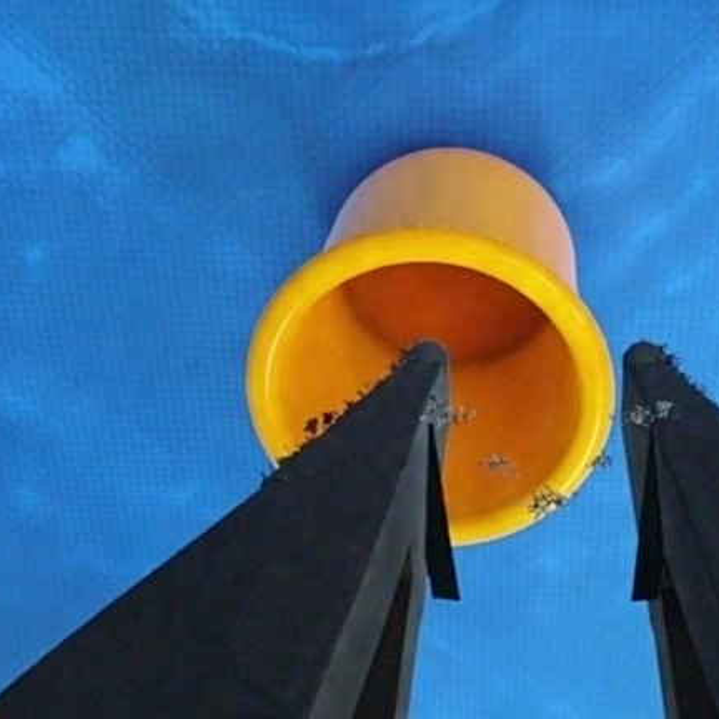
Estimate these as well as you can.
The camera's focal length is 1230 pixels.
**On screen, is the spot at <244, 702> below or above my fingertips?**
Below.

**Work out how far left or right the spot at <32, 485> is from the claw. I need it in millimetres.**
116 mm to the left.

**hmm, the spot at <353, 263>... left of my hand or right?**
Left.

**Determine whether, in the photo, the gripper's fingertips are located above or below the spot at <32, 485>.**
Above.

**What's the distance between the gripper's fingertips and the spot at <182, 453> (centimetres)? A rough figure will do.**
15 cm.

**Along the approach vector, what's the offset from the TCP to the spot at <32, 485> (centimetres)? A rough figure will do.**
8 cm.

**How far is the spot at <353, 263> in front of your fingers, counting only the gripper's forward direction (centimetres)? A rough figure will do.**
4 cm.

